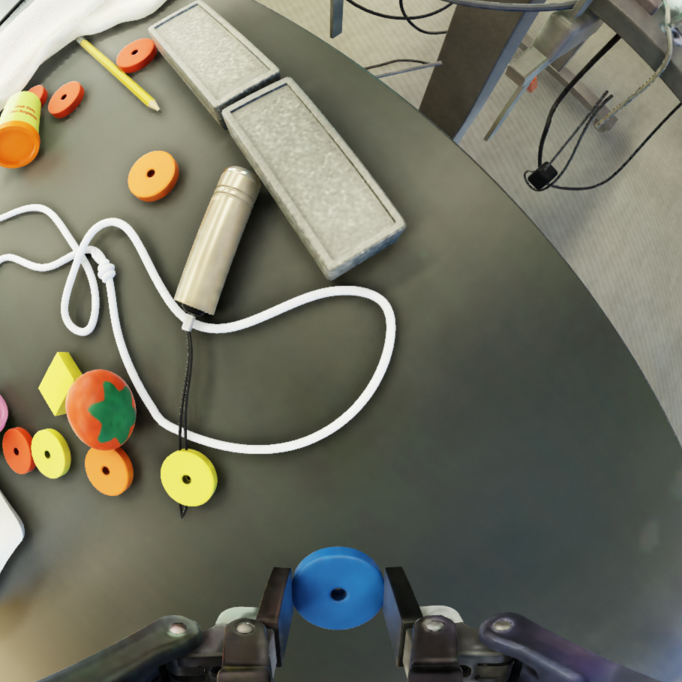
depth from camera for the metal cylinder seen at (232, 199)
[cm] ~19.0 cm.
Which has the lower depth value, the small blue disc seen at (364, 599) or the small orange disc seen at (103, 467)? The small blue disc.
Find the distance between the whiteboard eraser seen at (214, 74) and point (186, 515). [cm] ~28.9 cm.
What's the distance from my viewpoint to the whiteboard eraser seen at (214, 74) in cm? ~19.0 cm.
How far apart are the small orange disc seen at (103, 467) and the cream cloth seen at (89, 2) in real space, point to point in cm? ~40.5 cm.
